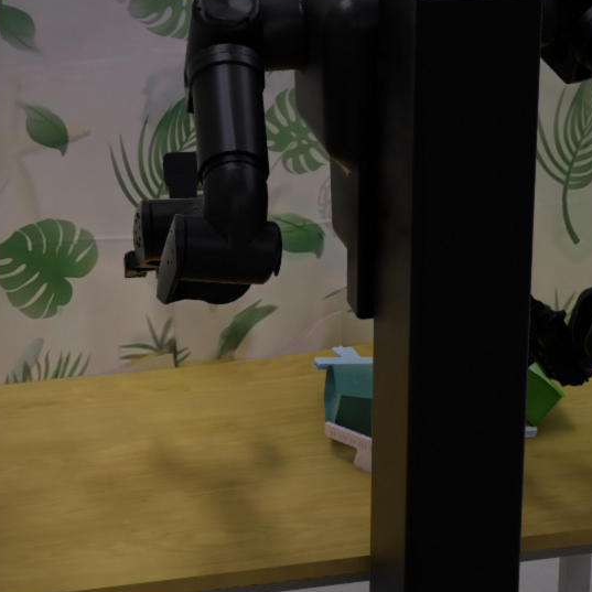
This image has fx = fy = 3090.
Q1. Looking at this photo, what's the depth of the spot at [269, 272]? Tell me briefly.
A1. I'd estimate 3.62 m.

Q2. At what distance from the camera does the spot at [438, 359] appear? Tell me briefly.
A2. 3.67 m or so.

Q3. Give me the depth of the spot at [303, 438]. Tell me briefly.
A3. It's about 4.30 m away.

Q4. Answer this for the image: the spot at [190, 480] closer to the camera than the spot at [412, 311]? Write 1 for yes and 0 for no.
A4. 0

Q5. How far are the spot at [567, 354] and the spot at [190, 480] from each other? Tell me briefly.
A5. Just about 0.59 m.

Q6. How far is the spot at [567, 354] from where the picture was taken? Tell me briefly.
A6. Around 3.91 m.

